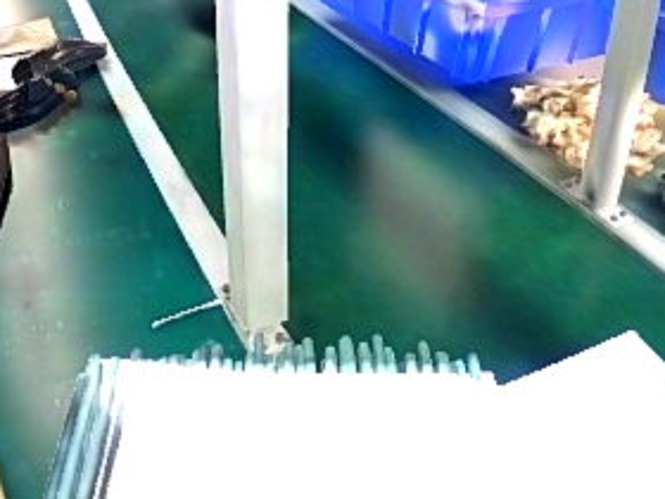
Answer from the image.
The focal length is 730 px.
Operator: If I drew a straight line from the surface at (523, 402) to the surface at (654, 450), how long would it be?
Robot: ~0.039 metres
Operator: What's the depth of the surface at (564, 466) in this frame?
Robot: ~0.179 metres
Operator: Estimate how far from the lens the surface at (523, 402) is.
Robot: ~0.197 metres
